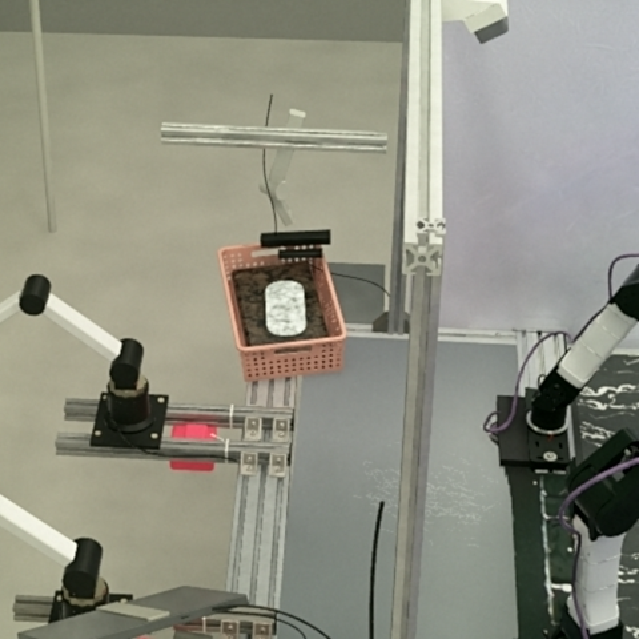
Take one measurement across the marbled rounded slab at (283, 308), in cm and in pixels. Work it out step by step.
True size ≈ 7.3 cm
Endpoints: (266, 308), (304, 308)
Apparent size = 304 − 266 = 38 px
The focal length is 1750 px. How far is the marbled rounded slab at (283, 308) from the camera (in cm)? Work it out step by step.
Distance from the camera = focal length × true size / apparent size = 1750 × 7.3 / 38 = 336.2 cm
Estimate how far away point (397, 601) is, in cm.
212.3
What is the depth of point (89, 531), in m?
4.03
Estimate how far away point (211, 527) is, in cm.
403.2
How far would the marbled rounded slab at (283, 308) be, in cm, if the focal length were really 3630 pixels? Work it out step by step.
Distance from the camera = focal length × true size / apparent size = 3630 × 7.3 / 38 = 697.3 cm
